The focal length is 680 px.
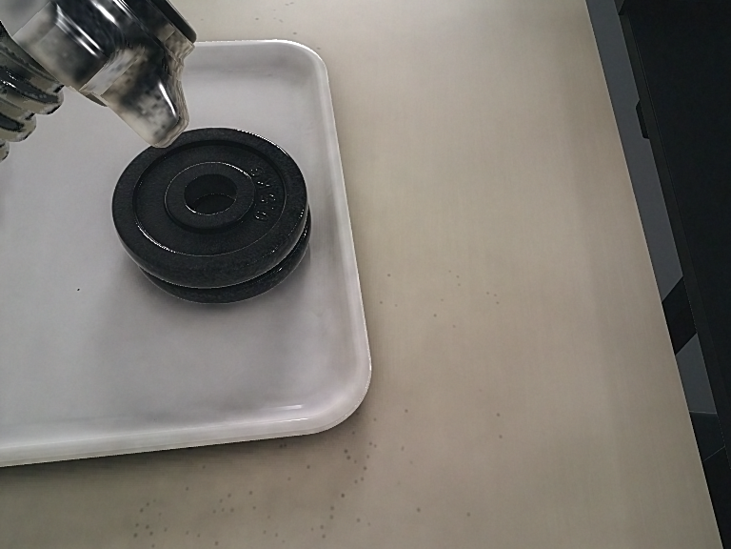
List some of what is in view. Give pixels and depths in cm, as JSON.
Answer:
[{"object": "black plate", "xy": [171, 224], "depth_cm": 32.3}]

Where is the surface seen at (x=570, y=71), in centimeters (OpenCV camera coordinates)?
(13.7, -13.5, 45.2)

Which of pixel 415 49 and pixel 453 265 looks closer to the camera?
pixel 453 265

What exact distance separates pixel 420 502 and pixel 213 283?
0.134 m

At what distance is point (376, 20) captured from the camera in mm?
471

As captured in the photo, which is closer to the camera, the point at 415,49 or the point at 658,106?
the point at 658,106

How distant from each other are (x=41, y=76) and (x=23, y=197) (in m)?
0.292

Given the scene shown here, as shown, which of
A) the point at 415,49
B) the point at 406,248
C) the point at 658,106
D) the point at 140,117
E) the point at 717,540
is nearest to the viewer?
the point at 140,117

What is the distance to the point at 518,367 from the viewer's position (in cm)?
32.6

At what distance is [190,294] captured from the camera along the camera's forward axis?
0.321m

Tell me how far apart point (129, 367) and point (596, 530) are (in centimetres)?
21.7

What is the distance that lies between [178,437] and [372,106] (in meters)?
0.237

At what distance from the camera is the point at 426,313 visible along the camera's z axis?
13.39 inches

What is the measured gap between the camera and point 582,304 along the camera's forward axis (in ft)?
1.144

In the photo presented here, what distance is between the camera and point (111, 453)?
27.8 cm

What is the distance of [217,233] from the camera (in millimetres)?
322

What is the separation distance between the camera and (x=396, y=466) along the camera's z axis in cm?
29.6

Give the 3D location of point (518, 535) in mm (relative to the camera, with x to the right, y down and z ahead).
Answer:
(64, 109, 282)
